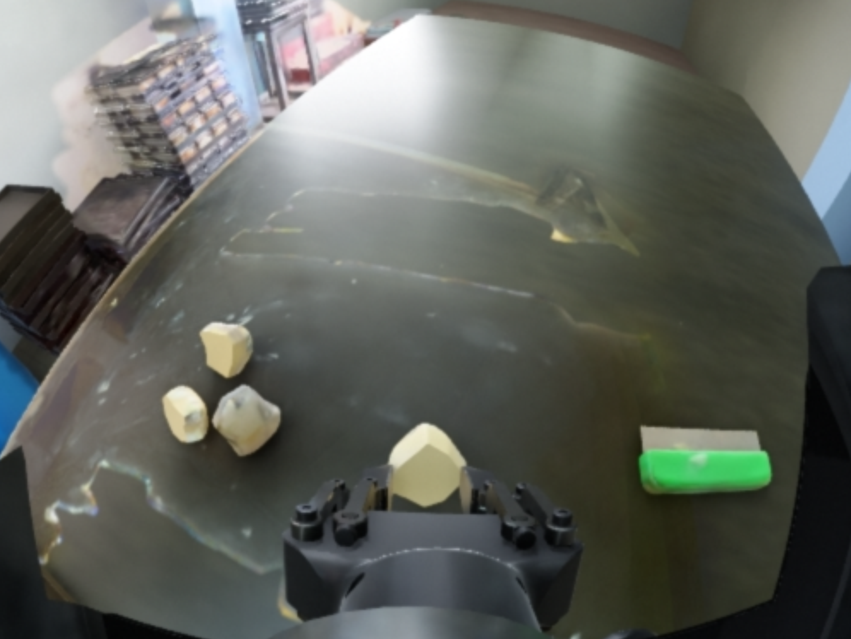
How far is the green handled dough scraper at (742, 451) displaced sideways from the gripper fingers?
right by 26.0 cm
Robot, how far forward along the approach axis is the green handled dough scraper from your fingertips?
about 3.9 cm
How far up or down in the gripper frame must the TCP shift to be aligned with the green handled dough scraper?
down by 1.5 cm
